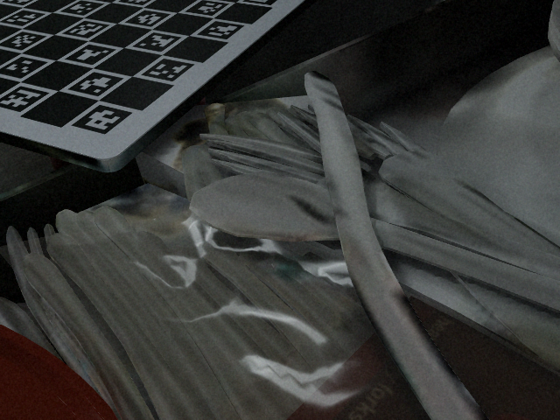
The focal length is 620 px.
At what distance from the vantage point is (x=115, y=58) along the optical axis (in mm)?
256

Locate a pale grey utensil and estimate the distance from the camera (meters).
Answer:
[385, 294], 0.146 meters

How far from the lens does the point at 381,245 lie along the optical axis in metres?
0.162

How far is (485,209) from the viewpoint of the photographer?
0.170 m

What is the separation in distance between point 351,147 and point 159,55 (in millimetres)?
109

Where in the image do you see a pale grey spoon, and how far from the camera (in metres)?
[231, 197], 0.184 metres

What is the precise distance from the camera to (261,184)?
184mm

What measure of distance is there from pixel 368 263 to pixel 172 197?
8.0 cm

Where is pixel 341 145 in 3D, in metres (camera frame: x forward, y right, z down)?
(0.187, 0.019, -0.019)

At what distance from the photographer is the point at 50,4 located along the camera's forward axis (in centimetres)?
30.9

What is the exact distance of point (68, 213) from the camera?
198mm

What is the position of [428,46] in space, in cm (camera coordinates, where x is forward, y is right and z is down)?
(32.8, 7.9, -8.7)

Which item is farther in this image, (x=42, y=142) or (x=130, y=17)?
(x=130, y=17)

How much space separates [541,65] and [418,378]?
0.702 ft

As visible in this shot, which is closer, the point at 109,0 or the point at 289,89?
the point at 289,89

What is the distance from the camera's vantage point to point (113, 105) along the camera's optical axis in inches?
8.86

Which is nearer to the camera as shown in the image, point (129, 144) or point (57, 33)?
point (129, 144)

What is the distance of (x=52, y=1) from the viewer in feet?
1.025

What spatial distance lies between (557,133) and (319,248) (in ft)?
0.413
